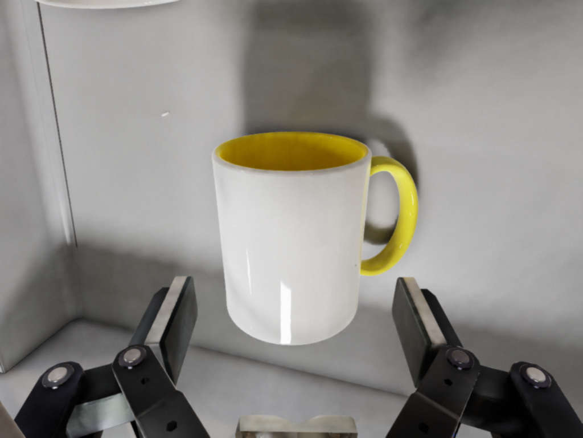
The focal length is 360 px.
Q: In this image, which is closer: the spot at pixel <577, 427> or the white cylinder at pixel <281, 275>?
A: the spot at pixel <577, 427>
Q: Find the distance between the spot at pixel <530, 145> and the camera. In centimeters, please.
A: 20.4 centimeters
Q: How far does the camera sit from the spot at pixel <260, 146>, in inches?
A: 8.6 inches
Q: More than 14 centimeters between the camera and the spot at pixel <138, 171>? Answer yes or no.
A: yes
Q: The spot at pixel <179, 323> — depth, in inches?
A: 5.1 inches
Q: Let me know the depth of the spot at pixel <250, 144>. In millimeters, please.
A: 213 millimeters
